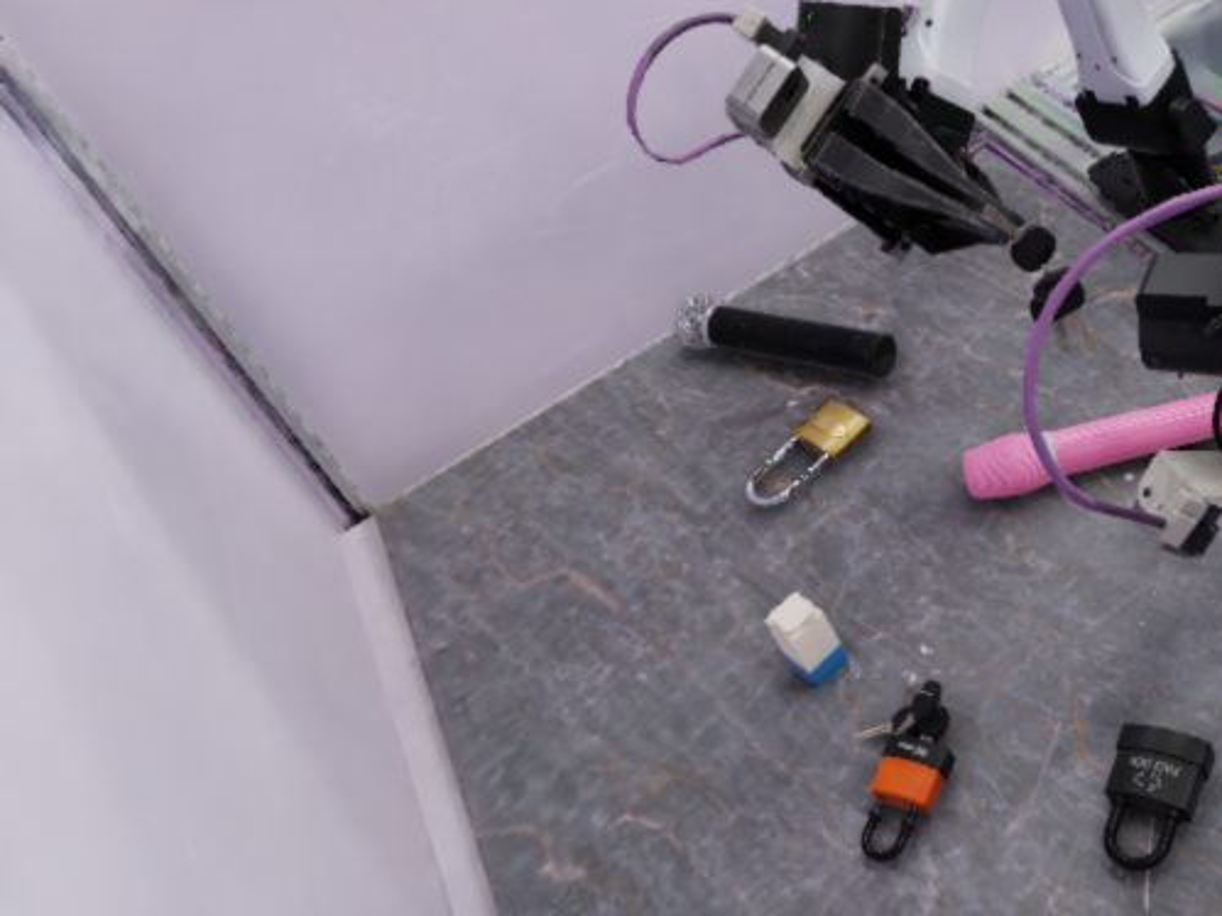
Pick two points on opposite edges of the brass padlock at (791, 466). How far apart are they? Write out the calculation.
Real span ≈ 11.4 cm
Opposite edges: (752, 502), (852, 411)
Span in the image = √((852 − 752)² + (502 − 411)²) = 135 px
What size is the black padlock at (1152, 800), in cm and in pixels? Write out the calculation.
Real span ≈ 8.9 cm
Opposite edges: (1134, 871), (1171, 730)
Span in the image = √((1171 − 1134)² + (871 − 730)²) = 146 px
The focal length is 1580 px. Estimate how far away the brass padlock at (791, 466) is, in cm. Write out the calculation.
Distance = focal length × real span ÷ span in the image = 1580 × 11.4 ÷ 135 = 133.4 cm
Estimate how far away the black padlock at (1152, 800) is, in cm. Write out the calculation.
Distance = focal length × real span ÷ span in the image = 1580 × 8.9 ÷ 146 = 96.3 cm
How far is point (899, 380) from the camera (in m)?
1.36
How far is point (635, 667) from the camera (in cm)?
122.2
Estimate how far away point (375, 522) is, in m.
1.49
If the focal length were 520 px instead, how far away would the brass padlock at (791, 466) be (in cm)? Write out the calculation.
Distance = focal length × real span ÷ span in the image = 520 × 11.4 ÷ 135 = 43.9 cm
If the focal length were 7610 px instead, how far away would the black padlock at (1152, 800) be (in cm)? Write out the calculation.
Distance = focal length × real span ÷ span in the image = 7610 × 8.9 ÷ 146 = 463.9 cm
